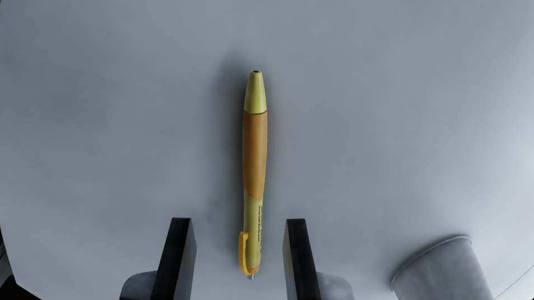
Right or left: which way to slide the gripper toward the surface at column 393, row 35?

right

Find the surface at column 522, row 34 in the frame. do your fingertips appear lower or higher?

lower

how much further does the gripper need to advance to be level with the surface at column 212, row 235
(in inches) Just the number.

1.2

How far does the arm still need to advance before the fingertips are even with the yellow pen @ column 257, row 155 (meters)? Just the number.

0.021

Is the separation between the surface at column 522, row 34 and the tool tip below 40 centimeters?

yes

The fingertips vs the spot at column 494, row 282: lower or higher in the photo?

higher

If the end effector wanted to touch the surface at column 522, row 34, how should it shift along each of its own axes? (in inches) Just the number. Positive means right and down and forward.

(6.2, -3.6, 1.2)

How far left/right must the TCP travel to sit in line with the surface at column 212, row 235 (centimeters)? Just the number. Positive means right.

-1.7

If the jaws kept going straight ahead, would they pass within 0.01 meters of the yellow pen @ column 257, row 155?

no

